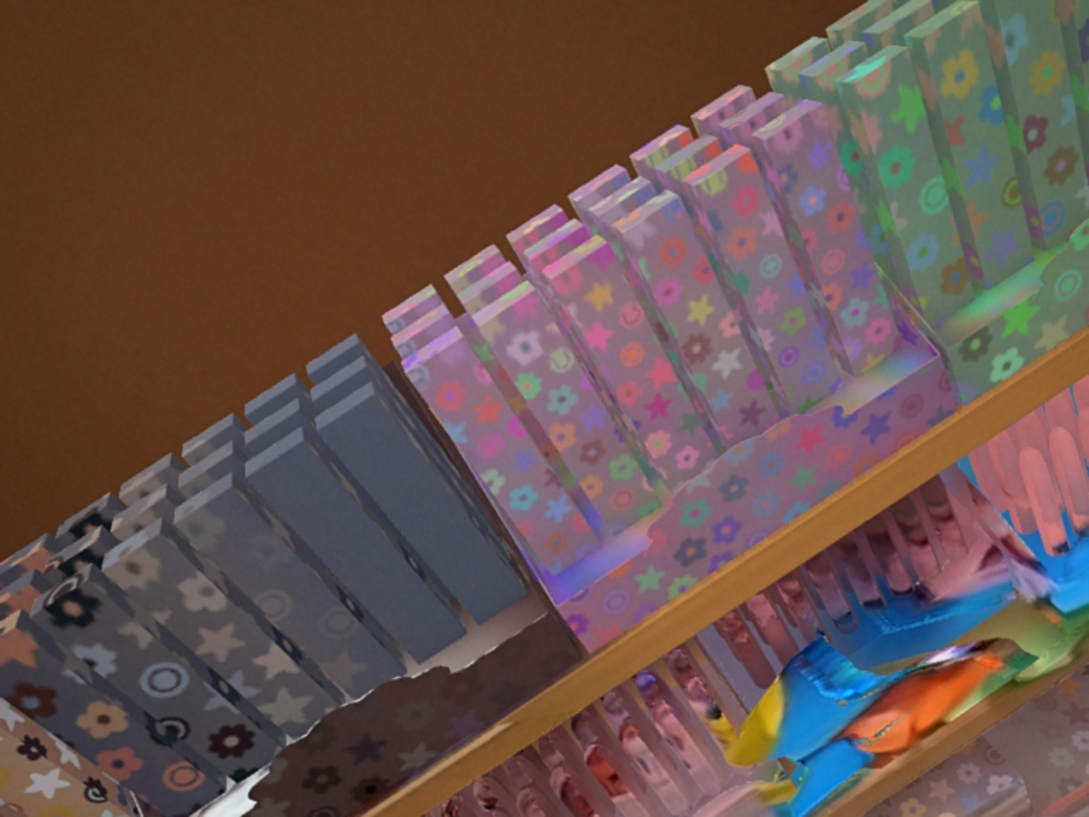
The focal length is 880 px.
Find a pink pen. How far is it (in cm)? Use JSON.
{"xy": [701, 702], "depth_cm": 52.1}
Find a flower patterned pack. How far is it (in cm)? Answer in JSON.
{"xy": [752, 203], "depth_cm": 38.4}
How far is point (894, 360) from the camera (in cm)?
44.0
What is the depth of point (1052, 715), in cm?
67.5
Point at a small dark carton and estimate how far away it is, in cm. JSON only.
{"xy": [291, 512], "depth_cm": 38.1}
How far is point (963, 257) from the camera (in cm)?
43.1
